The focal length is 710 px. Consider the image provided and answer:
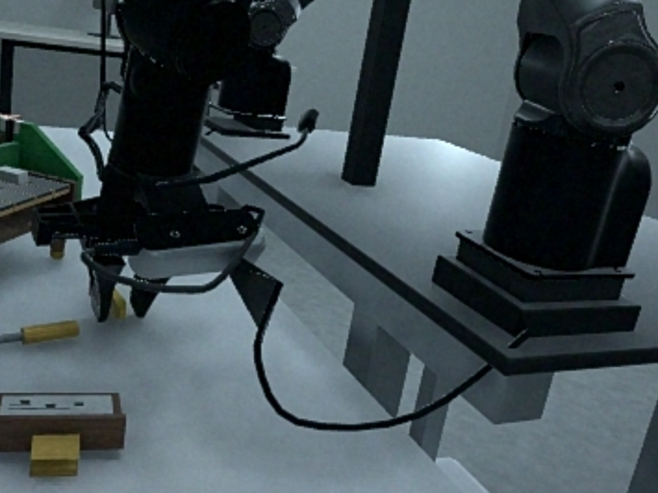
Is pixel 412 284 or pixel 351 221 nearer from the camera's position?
pixel 412 284

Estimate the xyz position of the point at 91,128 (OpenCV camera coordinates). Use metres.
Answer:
(-0.156, -0.077, 0.454)

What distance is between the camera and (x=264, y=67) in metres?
0.96

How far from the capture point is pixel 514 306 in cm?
45.5

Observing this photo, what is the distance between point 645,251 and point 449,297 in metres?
0.32

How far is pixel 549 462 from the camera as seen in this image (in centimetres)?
188.9

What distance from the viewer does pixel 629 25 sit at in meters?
0.41

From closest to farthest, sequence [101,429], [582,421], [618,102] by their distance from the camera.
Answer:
[101,429] → [618,102] → [582,421]

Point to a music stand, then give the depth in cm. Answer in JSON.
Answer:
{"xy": [13, 419], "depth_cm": 36.2}

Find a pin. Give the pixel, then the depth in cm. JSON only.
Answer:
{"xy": [56, 334], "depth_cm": 49.0}

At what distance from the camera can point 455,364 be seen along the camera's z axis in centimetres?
48.4

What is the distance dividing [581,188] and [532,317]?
8.5 centimetres

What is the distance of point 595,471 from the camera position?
1890 mm

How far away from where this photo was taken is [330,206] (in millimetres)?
687

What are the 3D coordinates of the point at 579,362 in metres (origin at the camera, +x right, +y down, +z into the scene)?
(0.152, 0.070, 0.451)

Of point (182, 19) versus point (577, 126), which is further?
point (577, 126)

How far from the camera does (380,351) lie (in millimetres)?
579

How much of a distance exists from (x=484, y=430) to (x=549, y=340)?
1.60 meters

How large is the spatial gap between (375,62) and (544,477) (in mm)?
1396
